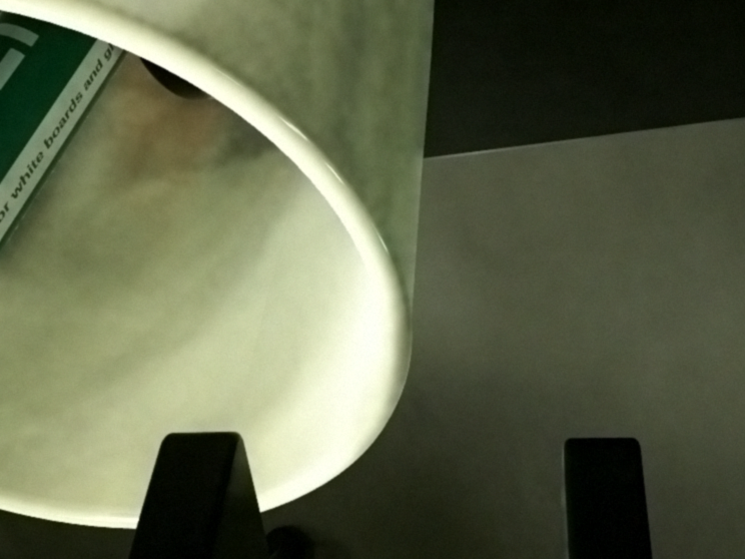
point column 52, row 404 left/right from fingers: left 2.1 inches
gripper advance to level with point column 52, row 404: 1.4 inches
